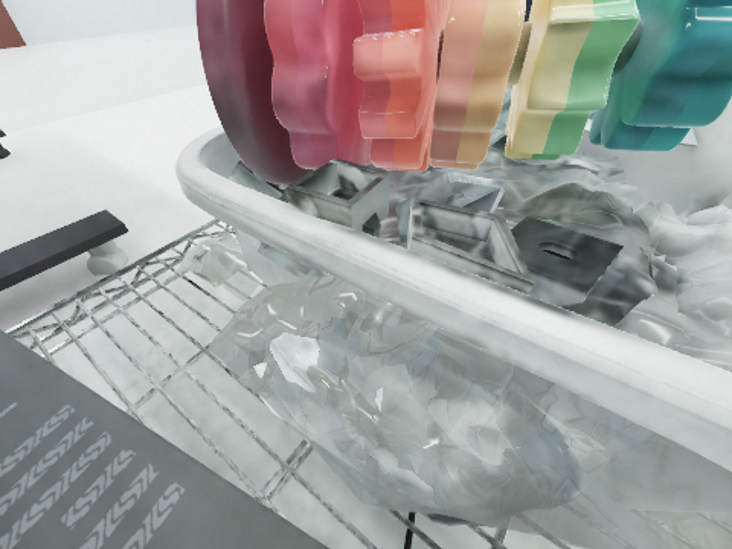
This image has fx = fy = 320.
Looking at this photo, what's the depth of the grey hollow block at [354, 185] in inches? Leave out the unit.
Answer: 6.3
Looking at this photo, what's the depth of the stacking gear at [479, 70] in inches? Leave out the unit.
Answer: 5.9
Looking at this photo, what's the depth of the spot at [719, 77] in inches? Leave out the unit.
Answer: 5.7
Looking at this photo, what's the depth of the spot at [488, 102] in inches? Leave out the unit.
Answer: 6.0
